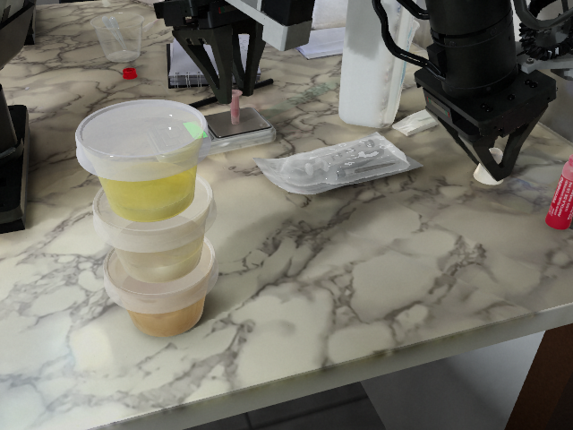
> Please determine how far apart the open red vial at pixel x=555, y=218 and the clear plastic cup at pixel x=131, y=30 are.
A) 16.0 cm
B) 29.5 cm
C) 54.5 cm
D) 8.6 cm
C)
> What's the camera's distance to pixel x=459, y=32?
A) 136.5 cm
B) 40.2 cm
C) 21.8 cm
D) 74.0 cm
B)
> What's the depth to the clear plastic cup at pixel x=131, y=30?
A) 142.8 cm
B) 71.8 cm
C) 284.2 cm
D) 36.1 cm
B)
